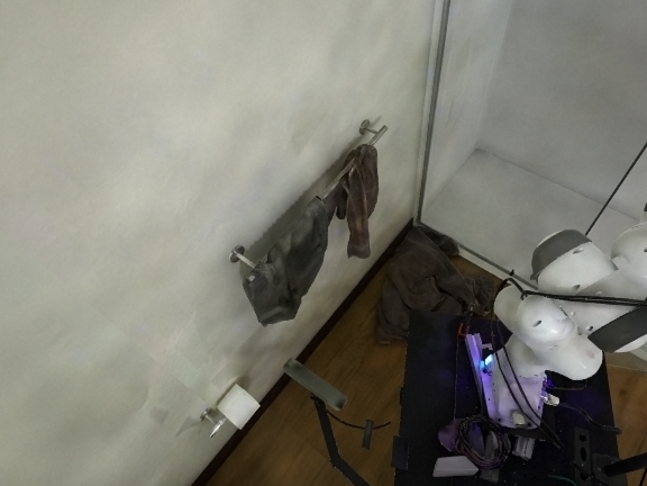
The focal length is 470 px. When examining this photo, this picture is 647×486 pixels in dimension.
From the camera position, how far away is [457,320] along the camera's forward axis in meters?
1.535

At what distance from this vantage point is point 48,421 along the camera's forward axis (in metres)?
1.055

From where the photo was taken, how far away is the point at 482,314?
2311 millimetres

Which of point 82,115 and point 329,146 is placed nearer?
point 82,115

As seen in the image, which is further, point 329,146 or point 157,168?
point 329,146

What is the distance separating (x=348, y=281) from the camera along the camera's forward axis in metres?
2.213

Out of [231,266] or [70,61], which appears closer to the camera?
[70,61]

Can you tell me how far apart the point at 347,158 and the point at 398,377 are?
116.2cm

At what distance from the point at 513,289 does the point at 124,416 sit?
1060 millimetres

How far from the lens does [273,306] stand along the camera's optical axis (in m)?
1.419

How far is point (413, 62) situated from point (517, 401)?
3.639ft

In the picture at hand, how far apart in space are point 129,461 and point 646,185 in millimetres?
2557

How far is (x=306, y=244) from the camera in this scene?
140.5 centimetres

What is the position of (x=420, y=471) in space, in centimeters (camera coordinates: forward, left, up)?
(132.0, -26.9, -62.8)

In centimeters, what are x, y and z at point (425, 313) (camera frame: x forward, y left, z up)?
(155.8, -33.8, -23.1)

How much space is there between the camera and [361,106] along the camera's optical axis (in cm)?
144.3

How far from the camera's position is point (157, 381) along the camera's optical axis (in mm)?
1328

